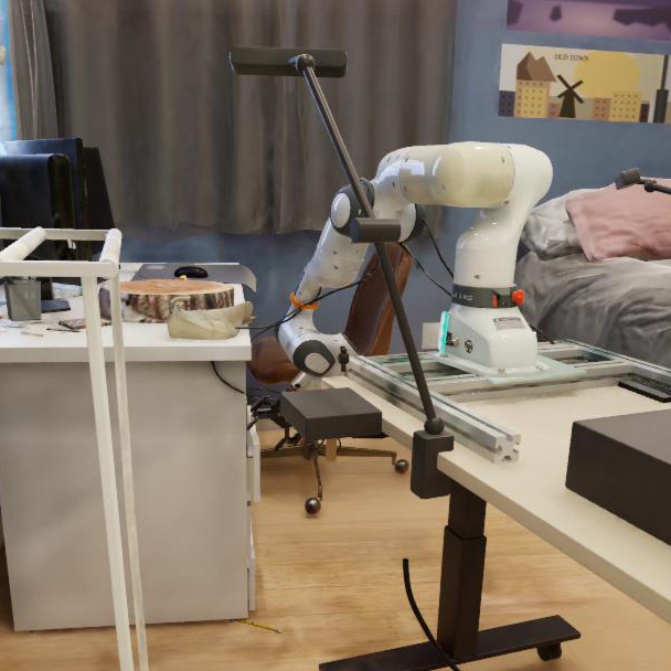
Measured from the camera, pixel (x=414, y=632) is 1.9 metres away.
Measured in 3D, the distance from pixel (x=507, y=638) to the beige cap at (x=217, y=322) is 1.0 metres.
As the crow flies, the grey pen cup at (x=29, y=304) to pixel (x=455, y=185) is 1.1 metres.
